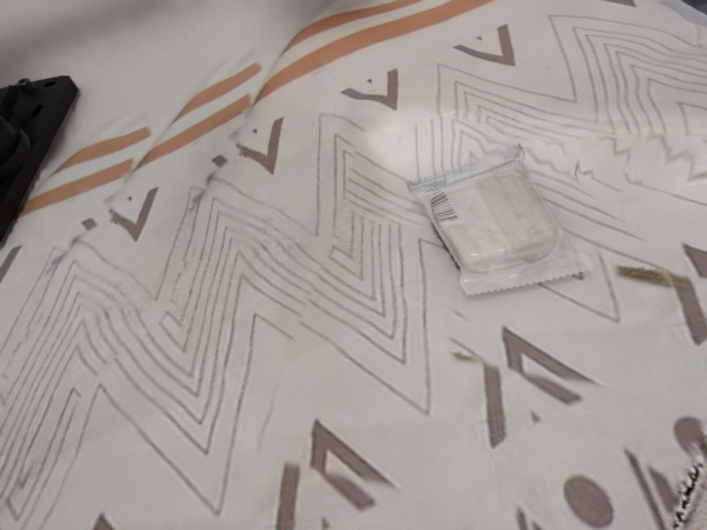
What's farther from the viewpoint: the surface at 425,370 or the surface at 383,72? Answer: the surface at 383,72
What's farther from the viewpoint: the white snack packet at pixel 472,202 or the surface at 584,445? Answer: the white snack packet at pixel 472,202
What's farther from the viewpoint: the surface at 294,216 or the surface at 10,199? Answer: the surface at 10,199
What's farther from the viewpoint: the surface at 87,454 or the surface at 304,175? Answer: the surface at 304,175
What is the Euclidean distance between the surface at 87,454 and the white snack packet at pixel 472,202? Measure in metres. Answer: 0.200 meters
